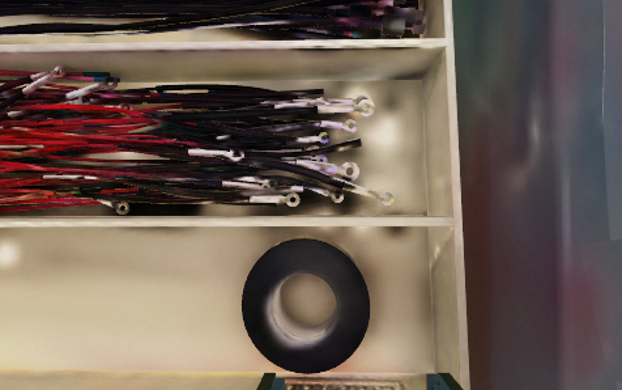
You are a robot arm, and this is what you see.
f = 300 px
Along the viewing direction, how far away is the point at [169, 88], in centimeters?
That's 19.6 centimeters.
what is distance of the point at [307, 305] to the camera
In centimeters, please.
Looks like 20.6 centimeters.
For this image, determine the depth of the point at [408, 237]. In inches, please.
8.0 inches, roughly.
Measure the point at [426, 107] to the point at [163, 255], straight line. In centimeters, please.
They're about 20.3 centimeters apart.
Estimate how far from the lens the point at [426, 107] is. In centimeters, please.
That's 19.9 centimeters.
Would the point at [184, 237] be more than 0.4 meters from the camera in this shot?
no
